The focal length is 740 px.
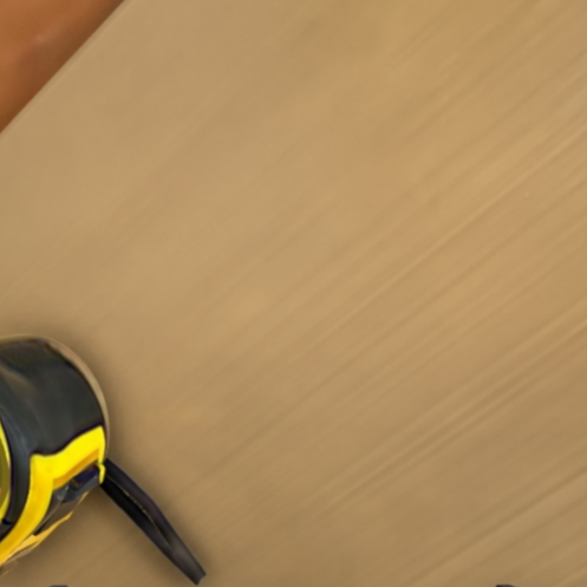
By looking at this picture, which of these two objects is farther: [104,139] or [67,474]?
[104,139]

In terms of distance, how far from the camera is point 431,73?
0.698 ft

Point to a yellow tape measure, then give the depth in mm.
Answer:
(5, 412), 220 mm

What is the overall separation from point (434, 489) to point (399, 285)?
6.1 cm

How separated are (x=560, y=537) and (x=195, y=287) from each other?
0.131 m

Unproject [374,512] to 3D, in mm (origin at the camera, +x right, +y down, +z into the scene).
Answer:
(24, 66, 227)

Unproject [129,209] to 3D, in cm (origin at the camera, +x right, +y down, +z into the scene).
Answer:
(-5.6, -2.9, 24.9)

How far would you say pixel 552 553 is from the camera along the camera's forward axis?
0.211 m

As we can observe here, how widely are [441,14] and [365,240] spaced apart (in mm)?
69

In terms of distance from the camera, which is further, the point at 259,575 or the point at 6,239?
the point at 6,239

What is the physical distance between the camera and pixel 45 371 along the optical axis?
23.4cm

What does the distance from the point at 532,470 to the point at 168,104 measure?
0.522ft

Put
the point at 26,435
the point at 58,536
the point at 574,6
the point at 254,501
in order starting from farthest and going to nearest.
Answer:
1. the point at 58,536
2. the point at 254,501
3. the point at 26,435
4. the point at 574,6

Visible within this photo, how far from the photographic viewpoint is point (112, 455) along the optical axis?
0.843 feet

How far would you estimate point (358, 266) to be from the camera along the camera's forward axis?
0.224m

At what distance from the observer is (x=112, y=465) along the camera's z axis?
0.824ft

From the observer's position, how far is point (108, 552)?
0.260 meters

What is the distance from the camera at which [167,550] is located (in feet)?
0.804
